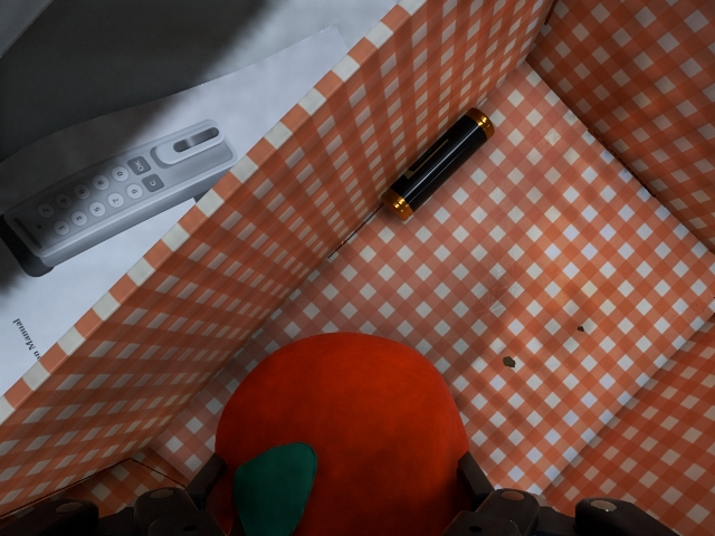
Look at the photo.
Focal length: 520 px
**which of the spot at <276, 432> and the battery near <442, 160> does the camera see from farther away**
the battery near <442, 160>

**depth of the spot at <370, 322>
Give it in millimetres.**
205 mm

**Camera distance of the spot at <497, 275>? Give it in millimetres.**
207 mm

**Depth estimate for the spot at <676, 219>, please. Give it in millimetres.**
207 mm

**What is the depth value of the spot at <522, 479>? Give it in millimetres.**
209 mm

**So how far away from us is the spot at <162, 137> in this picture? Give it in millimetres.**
208 mm

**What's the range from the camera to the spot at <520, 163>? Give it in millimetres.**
205 mm

